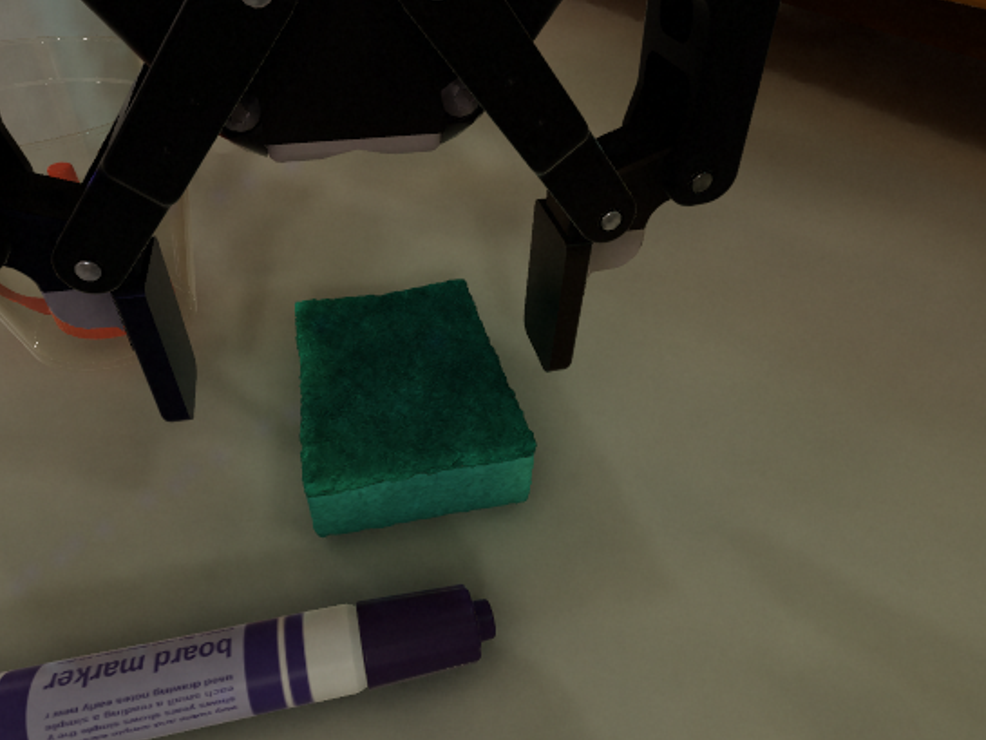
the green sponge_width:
6 cm
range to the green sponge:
18 cm
